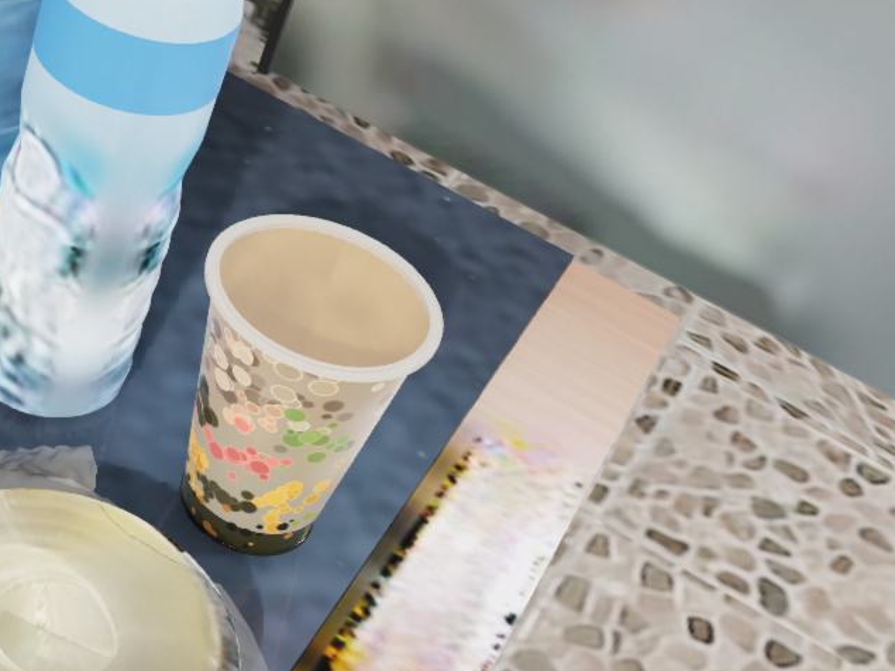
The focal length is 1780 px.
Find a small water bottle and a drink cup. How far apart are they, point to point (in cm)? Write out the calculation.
Small water bottle: at (62, 274), depth ≈ 59.4 cm
Drink cup: at (341, 346), depth ≈ 55.5 cm
Gap in the image plane ≈ 9.2 cm
Depth gap = 59.4 - 55.5 = 3.9 cm
Total distance = √(gap in the image plane² + depth gap²) = √(9.2² + 3.9²) = 10.0 cm
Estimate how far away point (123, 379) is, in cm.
64.5
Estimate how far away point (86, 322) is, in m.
0.607
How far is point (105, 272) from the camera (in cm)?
59.5
